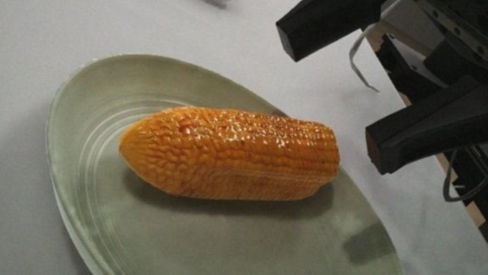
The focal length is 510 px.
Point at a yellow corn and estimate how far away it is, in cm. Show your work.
Pixel: (265, 161)
Edges: (226, 199), (231, 109)
Span in pixels = sqrt((231 - 226)^2 + (199 - 109)^2) = 90 px
True span: about 4.4 cm
Distance from the camera = focal length * true span / span in pixels = 510 * 4.4 / 90 = 24.9 cm
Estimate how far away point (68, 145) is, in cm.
21.8
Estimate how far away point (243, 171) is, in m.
0.239
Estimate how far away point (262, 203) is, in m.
0.275
